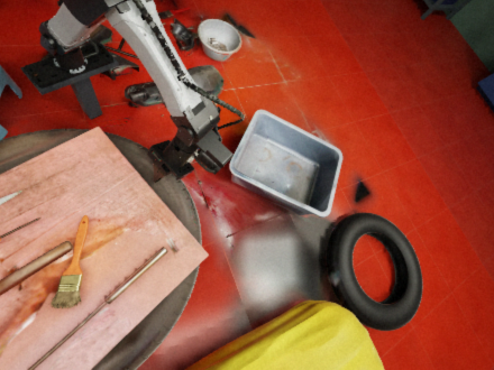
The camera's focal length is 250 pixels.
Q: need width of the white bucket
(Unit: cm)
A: 19.8 centimeters.
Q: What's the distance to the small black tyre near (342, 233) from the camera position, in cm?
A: 92.8 centimeters.
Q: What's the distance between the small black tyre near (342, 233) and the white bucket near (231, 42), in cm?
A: 99.1 centimeters.
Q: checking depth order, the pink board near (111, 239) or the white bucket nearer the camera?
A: The pink board.
